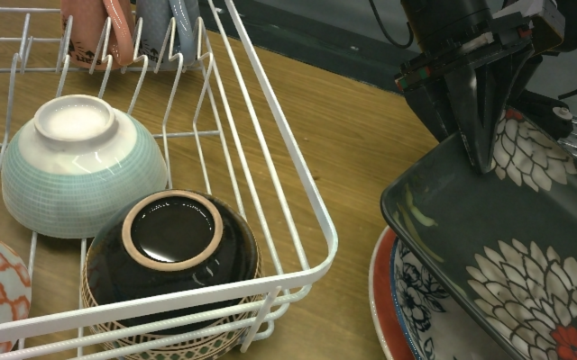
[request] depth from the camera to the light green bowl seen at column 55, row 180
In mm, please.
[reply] 256 millimetres from the camera.
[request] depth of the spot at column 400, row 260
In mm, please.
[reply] 282 millimetres from the camera.
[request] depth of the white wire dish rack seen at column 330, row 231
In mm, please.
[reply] 193 millimetres from the camera.
